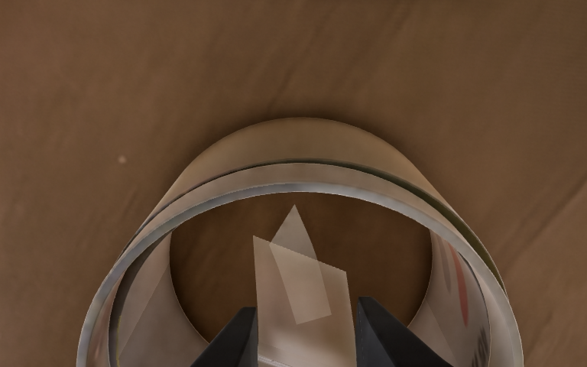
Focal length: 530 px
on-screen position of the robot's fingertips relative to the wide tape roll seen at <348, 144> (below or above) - below
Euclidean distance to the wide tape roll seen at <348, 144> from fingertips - 1.6 inches
